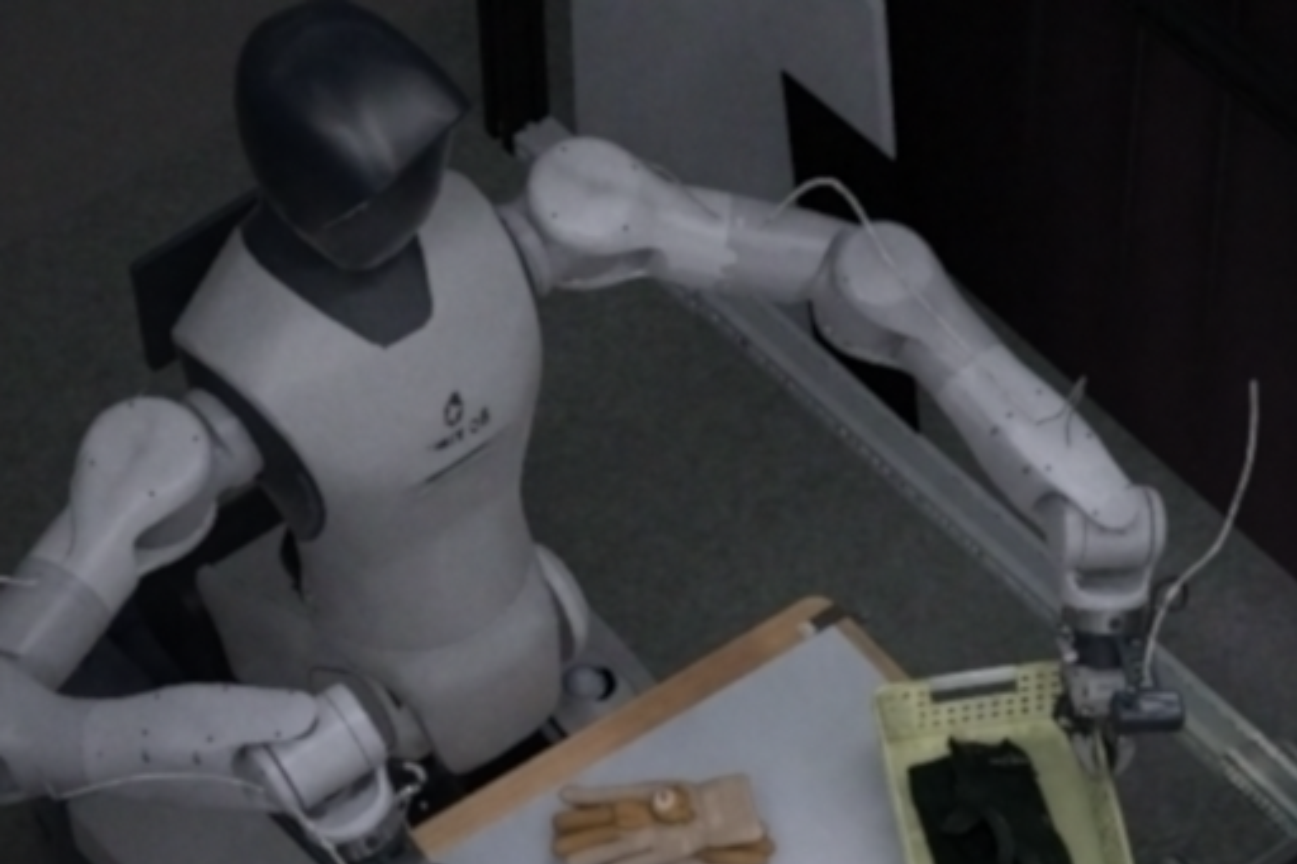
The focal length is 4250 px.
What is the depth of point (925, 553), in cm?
517.1
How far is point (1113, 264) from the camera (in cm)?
490.4
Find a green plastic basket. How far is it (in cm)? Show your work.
Position in the image: (1088, 804)
Opposite edges: (899, 833), (1111, 784)
Span in the image = sqrt((1111 - 899)**2 + (833 - 784)**2) = 218 px
Real span ~ 21.1 cm
Distance from the camera = focal length * real span / span in the image = 4250 * 21.1 / 218 = 411.4 cm
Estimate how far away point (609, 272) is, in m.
4.01
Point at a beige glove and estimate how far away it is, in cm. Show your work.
Position in the image: (682, 824)
Opposite edges: (565, 835), (762, 822)
Span in the image = sqrt((762 - 565)**2 + (835 - 822)**2) = 197 px
Real span ~ 19.0 cm
Distance from the camera = focal length * real span / span in the image = 4250 * 19.0 / 197 = 409.9 cm
